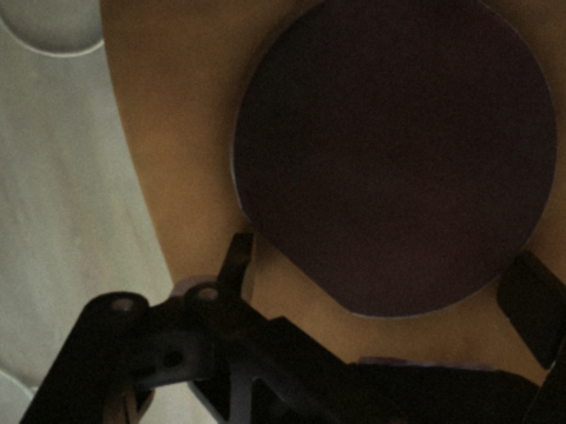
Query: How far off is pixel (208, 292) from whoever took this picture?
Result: 0.111 m from the camera.
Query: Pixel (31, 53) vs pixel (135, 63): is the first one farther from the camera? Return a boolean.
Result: True
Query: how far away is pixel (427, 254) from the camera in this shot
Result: Depth: 0.141 m.
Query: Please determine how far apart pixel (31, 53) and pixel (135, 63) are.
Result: Estimated: 0.704 m.
